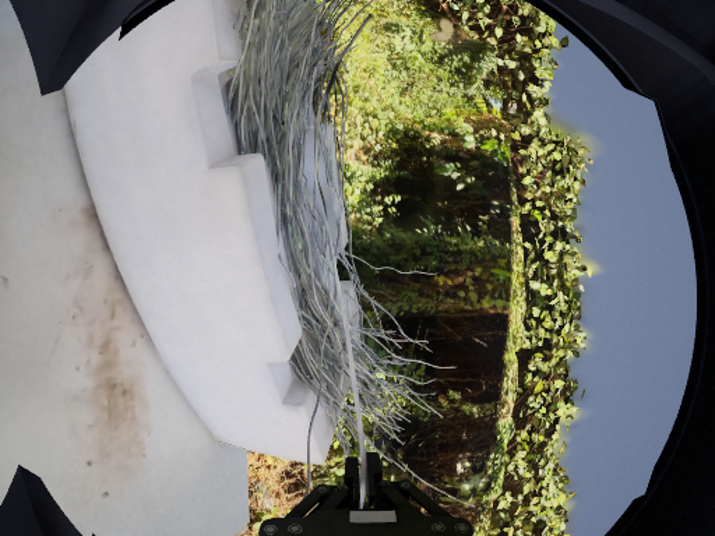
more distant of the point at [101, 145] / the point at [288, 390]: point at [288, 390]
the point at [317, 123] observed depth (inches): 7.6
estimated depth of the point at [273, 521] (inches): 4.3
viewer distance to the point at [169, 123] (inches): 8.8
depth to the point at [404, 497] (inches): 5.2
